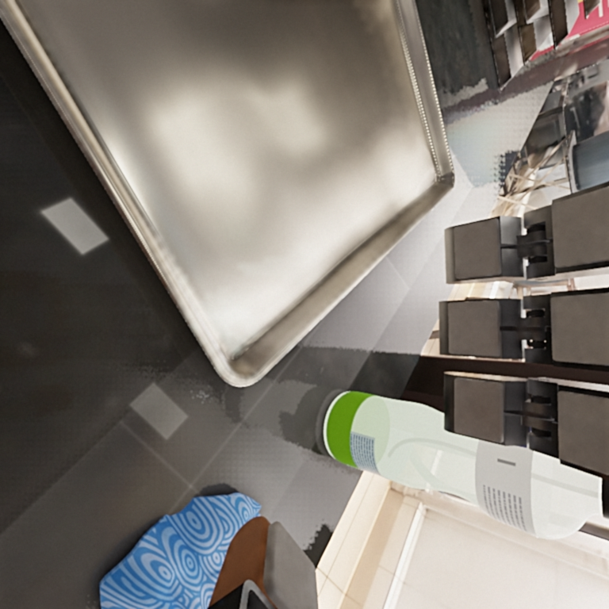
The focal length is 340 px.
(1) Which one is less deep in the scene, the spot at x=27, y=439 or the spot at x=185, y=64?
Solution: the spot at x=27, y=439
(2) Measured from the camera, is the spot at x=181, y=595 farther than the spot at x=383, y=20?
Solution: nope
(3) When you look at this picture and think about how far things are from the camera, which would you say is nearer, the spot at x=530, y=109 or the spot at x=281, y=315?
Solution: the spot at x=281, y=315
(4) Would you say the spot at x=256, y=552 sits under 200 mm away from the camera?
Solution: yep
